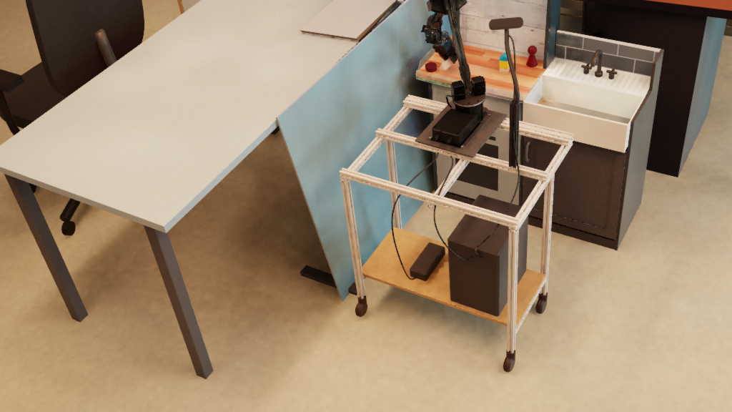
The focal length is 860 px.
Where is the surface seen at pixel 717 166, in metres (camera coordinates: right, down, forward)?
(1.323, -0.149, 3.228)

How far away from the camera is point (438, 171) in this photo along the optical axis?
314.8cm

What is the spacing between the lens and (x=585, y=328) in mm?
2697

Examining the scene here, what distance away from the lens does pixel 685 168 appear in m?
3.237

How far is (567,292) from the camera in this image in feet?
9.252

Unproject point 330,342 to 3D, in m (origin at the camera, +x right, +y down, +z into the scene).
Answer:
(-0.114, 0.437, 2.754)

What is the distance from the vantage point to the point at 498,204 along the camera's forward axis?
8.294 ft

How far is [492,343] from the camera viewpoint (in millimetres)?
2686

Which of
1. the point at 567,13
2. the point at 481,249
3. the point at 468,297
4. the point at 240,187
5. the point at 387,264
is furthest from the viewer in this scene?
the point at 567,13

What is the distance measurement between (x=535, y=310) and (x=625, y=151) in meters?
0.572

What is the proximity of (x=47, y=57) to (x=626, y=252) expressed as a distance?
2026mm

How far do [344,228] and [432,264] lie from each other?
0.332 meters

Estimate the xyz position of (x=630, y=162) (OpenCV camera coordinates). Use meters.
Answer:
(0.836, -0.137, 2.713)

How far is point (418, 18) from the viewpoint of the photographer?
3018 mm

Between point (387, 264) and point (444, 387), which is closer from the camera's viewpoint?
point (444, 387)

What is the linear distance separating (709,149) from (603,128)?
2.939 ft

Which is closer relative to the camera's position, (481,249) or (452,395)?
(481,249)

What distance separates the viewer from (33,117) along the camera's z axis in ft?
9.989

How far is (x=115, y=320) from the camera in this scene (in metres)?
2.919

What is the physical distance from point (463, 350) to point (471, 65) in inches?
37.94

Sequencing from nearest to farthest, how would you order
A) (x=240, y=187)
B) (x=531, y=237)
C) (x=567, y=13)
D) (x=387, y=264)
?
(x=387, y=264) → (x=531, y=237) → (x=240, y=187) → (x=567, y=13)

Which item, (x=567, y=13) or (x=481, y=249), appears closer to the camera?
(x=481, y=249)

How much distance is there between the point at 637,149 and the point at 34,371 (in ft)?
6.807
